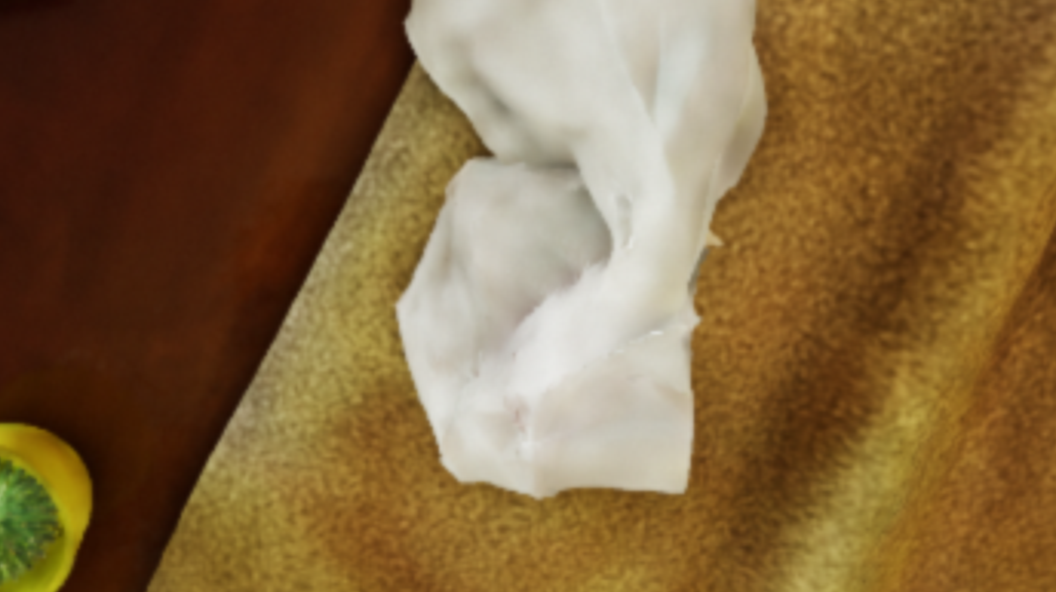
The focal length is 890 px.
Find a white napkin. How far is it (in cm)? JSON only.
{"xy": [569, 326], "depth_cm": 22.7}
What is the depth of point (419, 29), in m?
0.240
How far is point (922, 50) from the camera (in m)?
0.248
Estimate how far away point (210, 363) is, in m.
0.276
